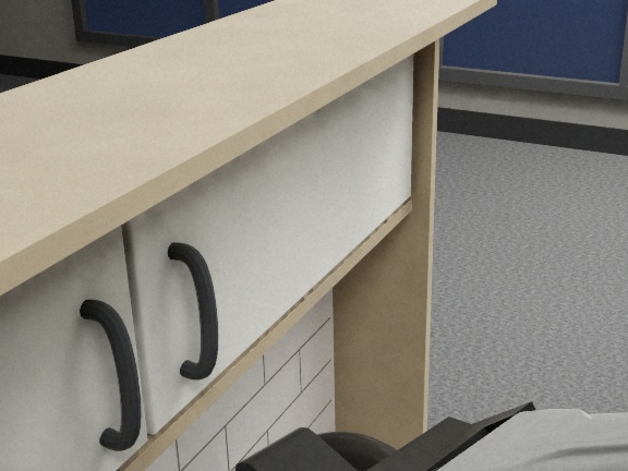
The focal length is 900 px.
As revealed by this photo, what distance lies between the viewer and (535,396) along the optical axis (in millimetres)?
1999

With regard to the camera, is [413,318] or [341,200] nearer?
[341,200]

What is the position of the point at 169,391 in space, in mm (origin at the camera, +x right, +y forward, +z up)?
(-61, 386, -67)

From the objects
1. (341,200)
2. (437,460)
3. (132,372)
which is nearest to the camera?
(437,460)

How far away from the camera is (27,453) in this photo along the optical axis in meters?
0.313

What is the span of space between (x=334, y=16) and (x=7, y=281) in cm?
30.8

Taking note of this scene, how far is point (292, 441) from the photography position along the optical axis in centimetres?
39.6

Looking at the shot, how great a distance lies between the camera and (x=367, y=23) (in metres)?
0.474

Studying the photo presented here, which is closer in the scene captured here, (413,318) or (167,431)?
(167,431)

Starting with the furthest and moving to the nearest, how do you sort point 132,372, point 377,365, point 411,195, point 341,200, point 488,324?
point 488,324
point 377,365
point 411,195
point 341,200
point 132,372

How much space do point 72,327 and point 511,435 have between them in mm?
156

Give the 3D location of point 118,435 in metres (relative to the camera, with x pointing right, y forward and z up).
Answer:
(-0.074, 0.344, -0.075)

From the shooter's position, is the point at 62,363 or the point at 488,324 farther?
the point at 488,324

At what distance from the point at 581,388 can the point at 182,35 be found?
1.760m

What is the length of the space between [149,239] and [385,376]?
37.3 cm

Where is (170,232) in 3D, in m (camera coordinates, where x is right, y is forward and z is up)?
(-0.058, 0.367, 0.001)

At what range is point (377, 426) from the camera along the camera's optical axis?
0.714 metres

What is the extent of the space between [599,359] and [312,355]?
1622 millimetres

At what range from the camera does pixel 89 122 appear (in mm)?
324

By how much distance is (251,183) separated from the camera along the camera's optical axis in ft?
1.373

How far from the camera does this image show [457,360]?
214.3 cm

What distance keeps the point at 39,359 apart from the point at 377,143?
0.948 ft

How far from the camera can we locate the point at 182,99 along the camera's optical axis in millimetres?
349
